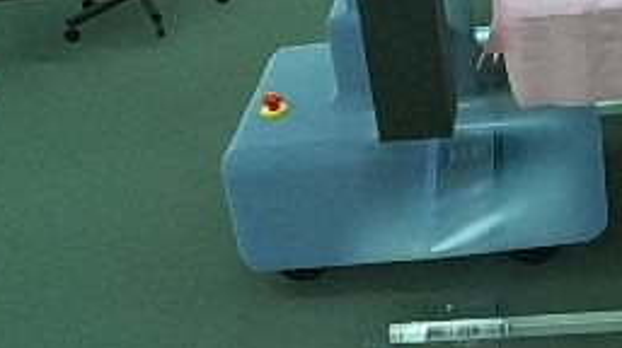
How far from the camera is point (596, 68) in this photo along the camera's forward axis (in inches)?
58.77

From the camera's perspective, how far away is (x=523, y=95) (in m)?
1.533

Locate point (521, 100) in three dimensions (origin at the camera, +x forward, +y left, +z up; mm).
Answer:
(1536, -304, 106)

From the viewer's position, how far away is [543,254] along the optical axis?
219.0cm

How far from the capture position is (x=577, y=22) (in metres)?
1.468

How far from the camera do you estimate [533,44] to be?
1.499 meters

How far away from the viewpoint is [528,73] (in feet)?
4.984

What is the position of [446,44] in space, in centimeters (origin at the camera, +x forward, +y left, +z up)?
(203.5, -25.9, 24.7)

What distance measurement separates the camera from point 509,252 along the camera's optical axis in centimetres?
219.9

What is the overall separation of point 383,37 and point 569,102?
520mm

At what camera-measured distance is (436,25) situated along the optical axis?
192.3 cm

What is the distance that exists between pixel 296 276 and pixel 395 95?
19.88 inches

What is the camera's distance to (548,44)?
149.3 centimetres

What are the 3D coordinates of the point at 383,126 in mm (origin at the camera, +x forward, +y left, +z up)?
(2042, -139, 90)
